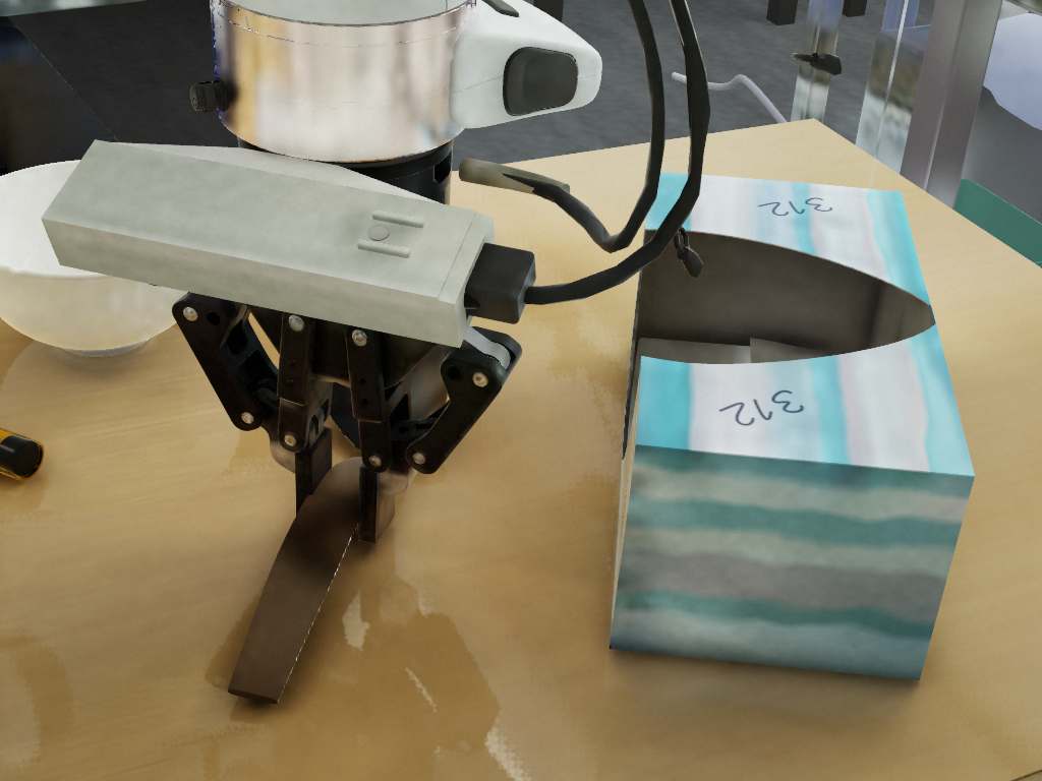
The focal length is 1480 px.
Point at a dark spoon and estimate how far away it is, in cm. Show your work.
Position in the image: (271, 626)
Opposite edges: (272, 565), (328, 590)
Size in pixels = √((328 − 272)² + (590 − 565)²) = 61 px
True size ≈ 2.4 cm
Distance = focal length × true size ÷ size in pixels = 1480 × 2.4 ÷ 61 = 58.2 cm
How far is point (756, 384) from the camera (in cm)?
54.5
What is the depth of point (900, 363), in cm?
56.2
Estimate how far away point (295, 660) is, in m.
0.537
